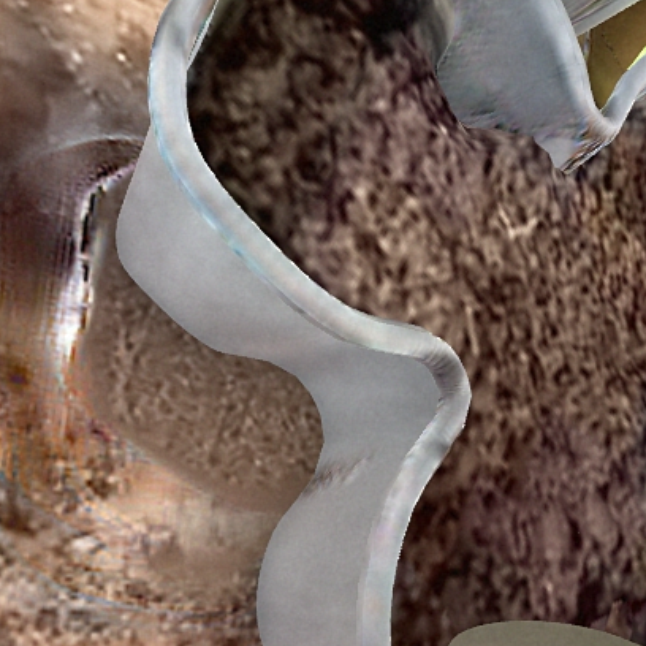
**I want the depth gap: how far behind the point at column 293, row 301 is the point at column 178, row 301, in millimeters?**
From the camera, the point at column 178, row 301 is more distant than the point at column 293, row 301 by 42 millimetres.

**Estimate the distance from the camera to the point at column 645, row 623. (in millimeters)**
The point at column 645, row 623 sits 165 millimetres from the camera.

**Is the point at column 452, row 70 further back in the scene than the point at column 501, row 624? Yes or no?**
yes

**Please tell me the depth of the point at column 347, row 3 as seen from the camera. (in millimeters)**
From the viewpoint of this photo, the point at column 347, row 3 is 161 millimetres away.

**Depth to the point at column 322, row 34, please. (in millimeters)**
The camera is separated from the point at column 322, row 34 by 155 millimetres.

